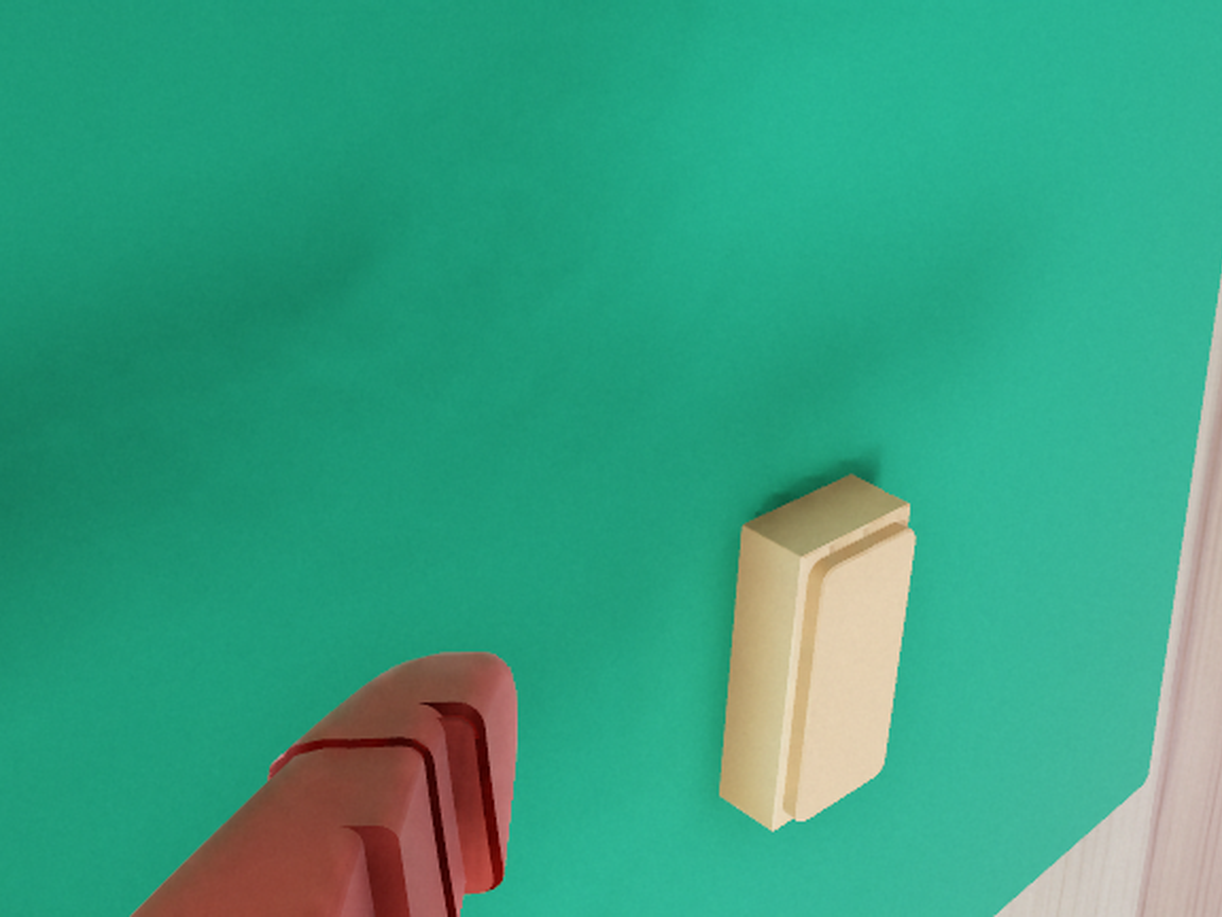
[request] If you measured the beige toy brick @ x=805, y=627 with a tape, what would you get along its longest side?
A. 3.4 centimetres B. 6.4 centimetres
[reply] A.
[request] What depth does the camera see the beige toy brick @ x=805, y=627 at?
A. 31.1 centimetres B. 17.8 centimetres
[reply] B.
